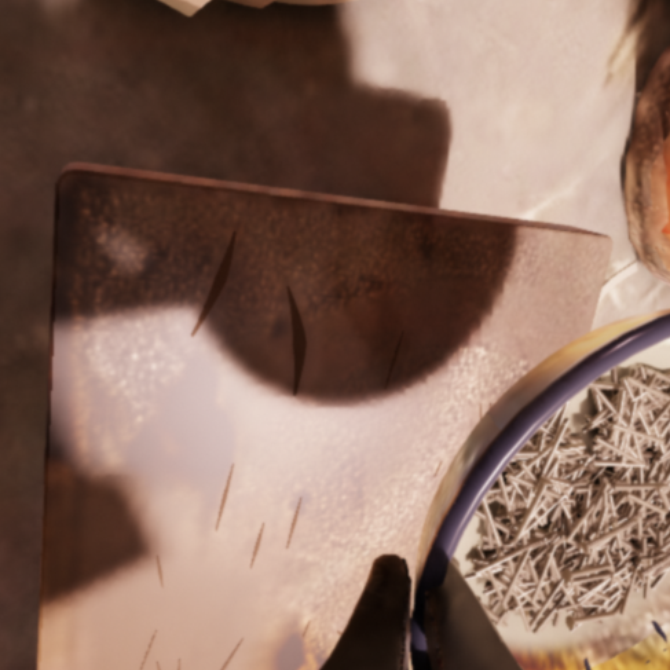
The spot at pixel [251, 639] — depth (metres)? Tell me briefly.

Depth: 0.201 m.

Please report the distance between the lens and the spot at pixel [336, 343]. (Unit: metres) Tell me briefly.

The spot at pixel [336, 343] sits about 0.176 m away.

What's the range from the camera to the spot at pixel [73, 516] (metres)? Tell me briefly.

That's 0.167 m.

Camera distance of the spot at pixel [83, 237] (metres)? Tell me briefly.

Roughly 0.145 m.

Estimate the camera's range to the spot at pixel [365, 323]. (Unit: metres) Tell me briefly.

About 0.177 m from the camera.

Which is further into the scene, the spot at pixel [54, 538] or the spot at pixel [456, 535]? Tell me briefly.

The spot at pixel [54, 538] is the farther one.

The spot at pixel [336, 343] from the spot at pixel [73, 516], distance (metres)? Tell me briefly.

roughly 0.081 m

